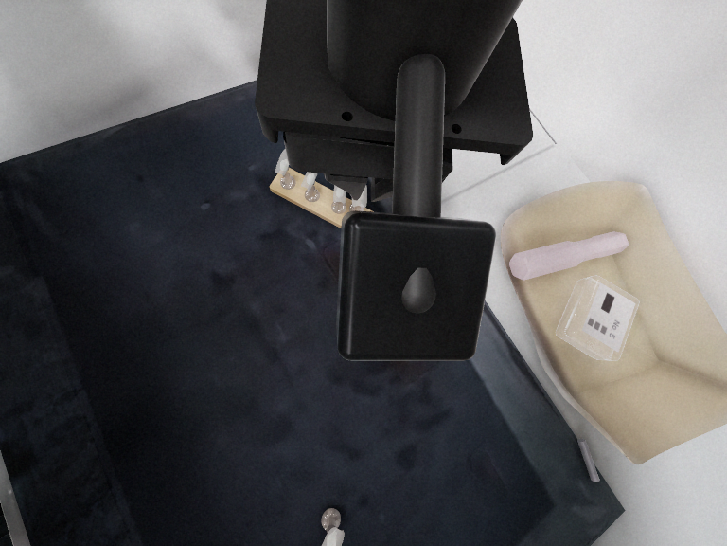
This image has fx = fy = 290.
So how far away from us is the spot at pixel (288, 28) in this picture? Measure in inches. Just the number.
4.1
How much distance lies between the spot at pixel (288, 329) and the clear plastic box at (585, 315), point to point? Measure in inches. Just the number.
8.8
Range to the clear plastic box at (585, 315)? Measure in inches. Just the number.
8.5
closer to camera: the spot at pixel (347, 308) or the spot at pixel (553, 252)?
spot at pixel (347, 308)
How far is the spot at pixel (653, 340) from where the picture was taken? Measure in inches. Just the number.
9.4
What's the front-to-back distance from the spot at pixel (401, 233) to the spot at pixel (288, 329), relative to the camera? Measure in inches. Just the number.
5.4
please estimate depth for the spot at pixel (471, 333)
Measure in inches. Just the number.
3.2
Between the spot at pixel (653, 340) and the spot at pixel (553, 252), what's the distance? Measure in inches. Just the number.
4.7
